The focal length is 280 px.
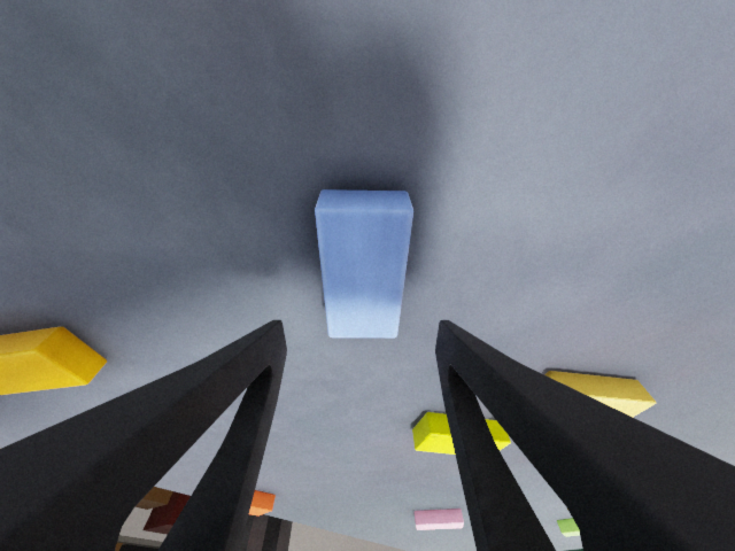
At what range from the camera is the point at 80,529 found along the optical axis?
0.029 meters

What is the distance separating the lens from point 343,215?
8.4 centimetres

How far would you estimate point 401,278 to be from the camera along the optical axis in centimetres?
10.0

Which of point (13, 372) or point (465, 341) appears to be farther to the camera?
point (13, 372)

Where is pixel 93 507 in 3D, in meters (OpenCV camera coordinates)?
(-0.030, 0.026, 0.031)

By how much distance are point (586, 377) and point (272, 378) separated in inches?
7.11

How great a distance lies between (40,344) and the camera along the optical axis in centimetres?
12.7

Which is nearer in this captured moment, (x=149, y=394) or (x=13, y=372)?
(x=149, y=394)

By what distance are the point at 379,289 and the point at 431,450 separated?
0.161 meters

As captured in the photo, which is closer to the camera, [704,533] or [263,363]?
[704,533]

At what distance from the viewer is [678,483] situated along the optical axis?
0.093ft

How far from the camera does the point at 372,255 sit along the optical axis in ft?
0.306

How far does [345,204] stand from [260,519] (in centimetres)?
68.5

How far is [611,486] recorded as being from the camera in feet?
0.097

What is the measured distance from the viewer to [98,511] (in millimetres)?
31

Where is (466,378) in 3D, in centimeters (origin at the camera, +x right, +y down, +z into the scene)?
(2.4, 2.5, 6.7)

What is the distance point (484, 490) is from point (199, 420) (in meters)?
0.063
